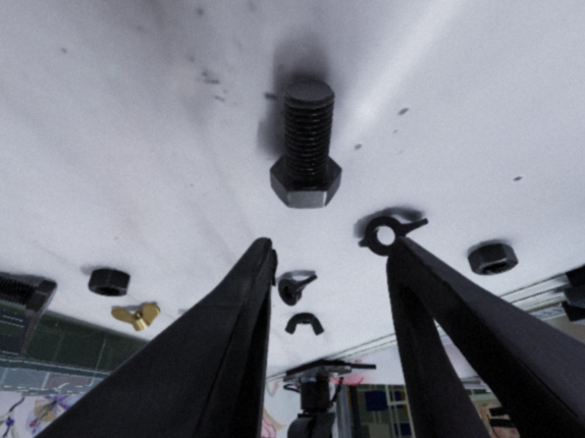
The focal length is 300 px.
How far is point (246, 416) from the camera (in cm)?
7.4
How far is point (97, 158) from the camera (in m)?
0.122
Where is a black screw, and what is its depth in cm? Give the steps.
Pixel: (313, 165)
Edges: (305, 79), (305, 208)
Size in the image = 208 − 79 = 129 px
True size ≈ 4.2 cm
Depth = focal length × true size ÷ size in the image = 300 × 4.2 ÷ 129 = 9.8 cm
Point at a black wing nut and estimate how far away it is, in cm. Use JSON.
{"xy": [384, 251], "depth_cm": 15.8}
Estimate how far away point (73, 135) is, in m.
0.112
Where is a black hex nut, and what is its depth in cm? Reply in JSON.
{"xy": [111, 284], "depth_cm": 20.4}
